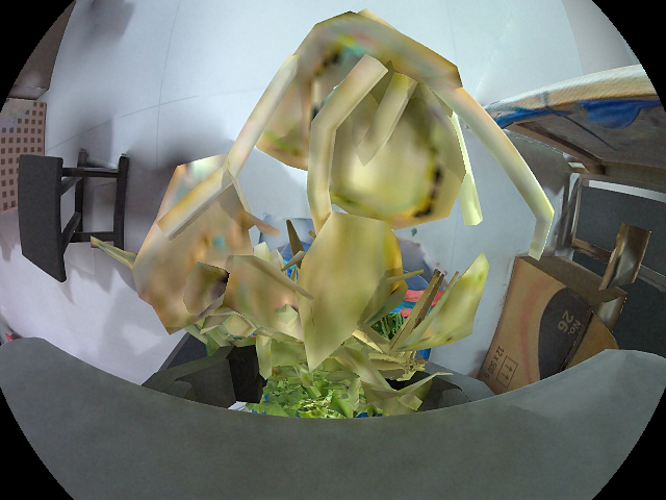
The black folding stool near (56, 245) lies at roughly 11.9 inches from the camera.
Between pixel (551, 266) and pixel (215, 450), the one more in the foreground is pixel (215, 450).
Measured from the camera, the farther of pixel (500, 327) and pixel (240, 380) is pixel (500, 327).
